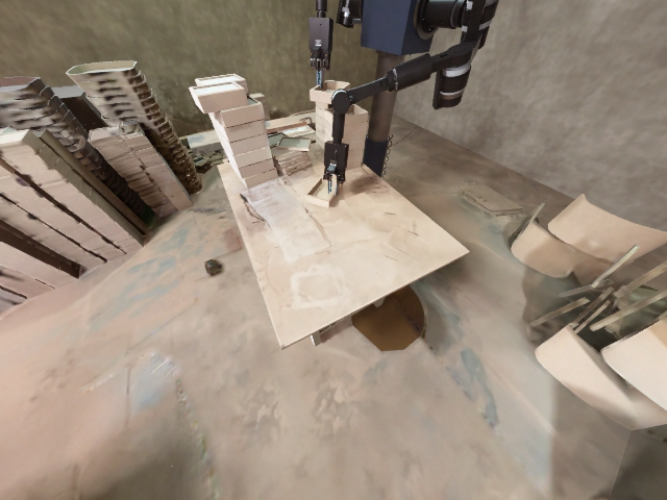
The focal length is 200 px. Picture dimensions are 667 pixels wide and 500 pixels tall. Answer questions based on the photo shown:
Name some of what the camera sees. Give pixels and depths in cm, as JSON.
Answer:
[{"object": "box", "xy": [233, 93], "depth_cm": 76.9}]

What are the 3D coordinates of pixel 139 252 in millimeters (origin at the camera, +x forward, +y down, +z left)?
(1757, 23, 1711)

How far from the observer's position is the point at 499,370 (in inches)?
47.73

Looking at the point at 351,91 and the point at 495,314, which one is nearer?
the point at 351,91

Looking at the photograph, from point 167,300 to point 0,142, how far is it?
3.826 ft

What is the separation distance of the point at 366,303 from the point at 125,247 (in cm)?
217.4

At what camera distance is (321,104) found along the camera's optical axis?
108.1 cm

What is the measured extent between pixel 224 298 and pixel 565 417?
7.134ft

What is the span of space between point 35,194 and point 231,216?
1139 millimetres

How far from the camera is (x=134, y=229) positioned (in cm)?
178.2

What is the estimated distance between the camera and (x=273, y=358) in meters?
1.245

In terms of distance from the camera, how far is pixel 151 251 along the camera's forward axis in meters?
1.765

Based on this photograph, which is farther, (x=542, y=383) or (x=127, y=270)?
(x=127, y=270)

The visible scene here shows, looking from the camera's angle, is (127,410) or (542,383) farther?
(542,383)

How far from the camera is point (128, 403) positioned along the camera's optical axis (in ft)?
3.611

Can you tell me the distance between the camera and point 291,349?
1279 mm

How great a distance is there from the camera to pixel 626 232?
118.9 centimetres

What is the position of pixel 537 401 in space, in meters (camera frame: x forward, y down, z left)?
(1.119, 0.850, -1.142)
